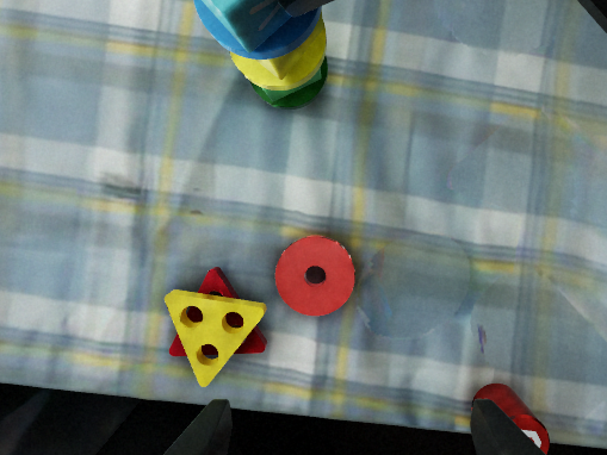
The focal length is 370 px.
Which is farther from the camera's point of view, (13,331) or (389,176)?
(13,331)

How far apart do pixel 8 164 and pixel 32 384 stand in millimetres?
127

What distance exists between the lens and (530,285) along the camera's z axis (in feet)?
0.669

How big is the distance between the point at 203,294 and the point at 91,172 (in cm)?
9.6

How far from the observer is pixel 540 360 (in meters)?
0.208

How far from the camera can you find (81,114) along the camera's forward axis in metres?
0.218

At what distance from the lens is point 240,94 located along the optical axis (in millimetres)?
208

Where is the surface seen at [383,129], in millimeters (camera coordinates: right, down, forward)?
(46, -57, 202)

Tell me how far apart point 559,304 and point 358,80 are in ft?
0.565

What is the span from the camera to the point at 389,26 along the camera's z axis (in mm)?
195

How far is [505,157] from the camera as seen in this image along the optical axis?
0.197 m

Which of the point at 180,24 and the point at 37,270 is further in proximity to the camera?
the point at 37,270

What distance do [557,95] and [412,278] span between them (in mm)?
132

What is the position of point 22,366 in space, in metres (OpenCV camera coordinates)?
(-0.160, 0.078, 0.239)

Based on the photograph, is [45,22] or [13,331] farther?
[13,331]

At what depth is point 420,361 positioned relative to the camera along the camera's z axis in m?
0.215

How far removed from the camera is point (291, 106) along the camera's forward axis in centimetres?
19.8

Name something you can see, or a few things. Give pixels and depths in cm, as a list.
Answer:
- yellow disc [317,48]: 15.7 cm
- red triangle [224,288]: 21.3 cm
- yellow triangle [193,336]: 20.9 cm
